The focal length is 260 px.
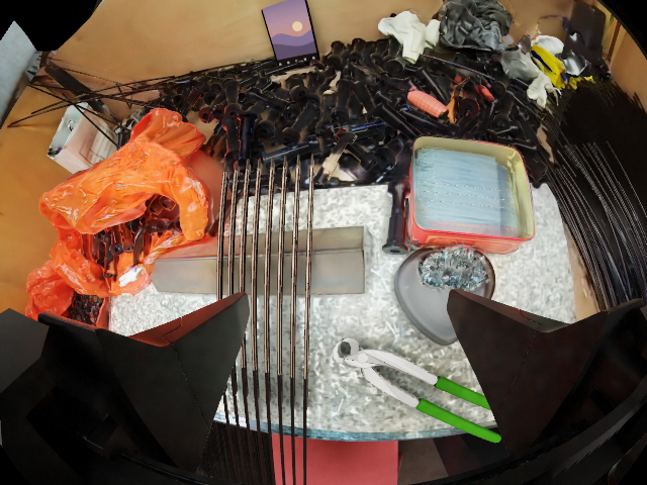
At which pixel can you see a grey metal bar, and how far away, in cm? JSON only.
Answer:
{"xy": [337, 269], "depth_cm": 23.6}

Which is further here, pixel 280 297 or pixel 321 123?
pixel 321 123

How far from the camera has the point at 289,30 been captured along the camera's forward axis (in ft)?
1.101

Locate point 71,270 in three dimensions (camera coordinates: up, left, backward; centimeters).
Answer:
(-4.2, 38.5, -26.7)

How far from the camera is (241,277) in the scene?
236 mm

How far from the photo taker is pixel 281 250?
9.05 inches

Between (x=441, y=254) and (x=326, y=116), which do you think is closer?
(x=441, y=254)

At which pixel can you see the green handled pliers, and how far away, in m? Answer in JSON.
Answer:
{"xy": [393, 390], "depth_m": 0.205}

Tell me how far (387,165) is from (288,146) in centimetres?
12.4

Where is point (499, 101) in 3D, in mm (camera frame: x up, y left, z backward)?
(190, -237, -261)

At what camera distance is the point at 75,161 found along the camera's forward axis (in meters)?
0.336

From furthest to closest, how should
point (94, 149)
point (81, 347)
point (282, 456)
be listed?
point (94, 149) > point (282, 456) > point (81, 347)

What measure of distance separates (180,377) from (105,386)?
0.87 inches

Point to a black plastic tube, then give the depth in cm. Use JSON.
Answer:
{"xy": [234, 91], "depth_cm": 32.5}

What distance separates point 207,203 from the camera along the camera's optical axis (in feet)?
0.833

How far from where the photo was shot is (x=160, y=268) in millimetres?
274

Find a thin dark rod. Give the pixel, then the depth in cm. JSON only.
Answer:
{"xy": [267, 310], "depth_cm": 23.0}

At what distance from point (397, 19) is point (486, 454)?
0.697 meters

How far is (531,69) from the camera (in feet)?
0.850

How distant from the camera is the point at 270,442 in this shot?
222 mm

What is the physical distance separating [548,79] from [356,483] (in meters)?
0.890
